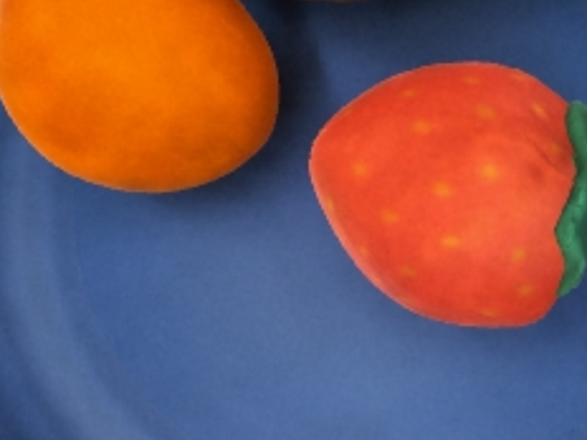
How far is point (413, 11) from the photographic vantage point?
146 mm

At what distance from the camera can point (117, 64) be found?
0.115 meters

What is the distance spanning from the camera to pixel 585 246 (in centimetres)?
7.6

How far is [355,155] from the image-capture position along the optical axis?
86 mm

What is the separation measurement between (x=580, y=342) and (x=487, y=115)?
0.218ft

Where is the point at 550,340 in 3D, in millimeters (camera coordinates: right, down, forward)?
(62, 29, 108)

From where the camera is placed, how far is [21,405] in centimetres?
15.0

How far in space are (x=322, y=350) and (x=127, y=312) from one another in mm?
51

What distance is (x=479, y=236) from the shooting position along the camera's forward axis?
0.075 meters

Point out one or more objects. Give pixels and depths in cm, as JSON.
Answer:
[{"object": "small orange toy", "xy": [112, 77], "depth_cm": 11.5}, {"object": "strawberry plush toy", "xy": [401, 190], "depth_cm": 8.0}]

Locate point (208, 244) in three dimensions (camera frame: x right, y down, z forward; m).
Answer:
(-0.018, 0.007, 0.149)

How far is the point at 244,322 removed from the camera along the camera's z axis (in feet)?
0.457

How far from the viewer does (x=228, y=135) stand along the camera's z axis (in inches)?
4.77

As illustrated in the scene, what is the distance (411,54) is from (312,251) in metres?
0.060
